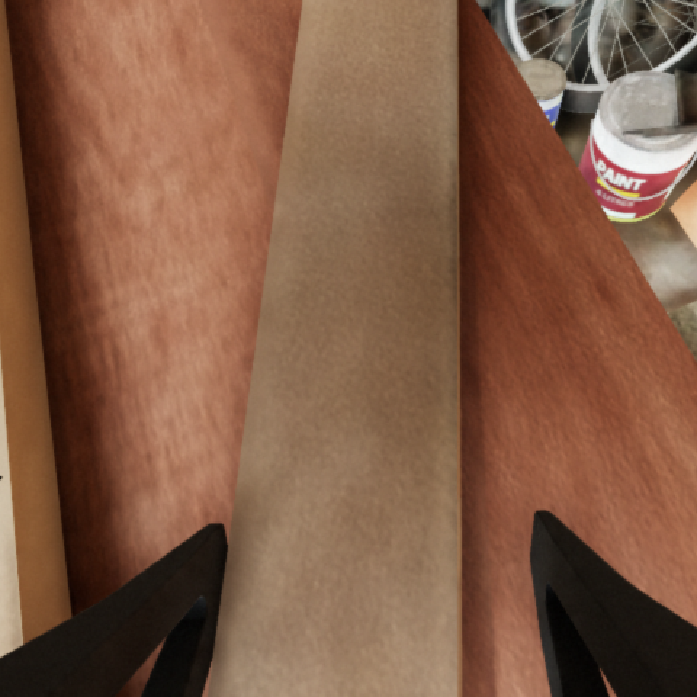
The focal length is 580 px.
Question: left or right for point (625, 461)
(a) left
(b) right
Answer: (b) right

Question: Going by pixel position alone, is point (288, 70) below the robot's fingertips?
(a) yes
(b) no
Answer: (b) no

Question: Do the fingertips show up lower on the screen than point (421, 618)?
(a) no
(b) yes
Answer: (a) no

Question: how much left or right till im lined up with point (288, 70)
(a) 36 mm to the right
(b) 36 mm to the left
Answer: (b) 36 mm to the left

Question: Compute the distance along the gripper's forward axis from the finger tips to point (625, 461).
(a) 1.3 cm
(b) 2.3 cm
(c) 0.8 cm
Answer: (b) 2.3 cm

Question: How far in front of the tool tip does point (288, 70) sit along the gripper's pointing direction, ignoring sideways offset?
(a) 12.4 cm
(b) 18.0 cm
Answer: (a) 12.4 cm

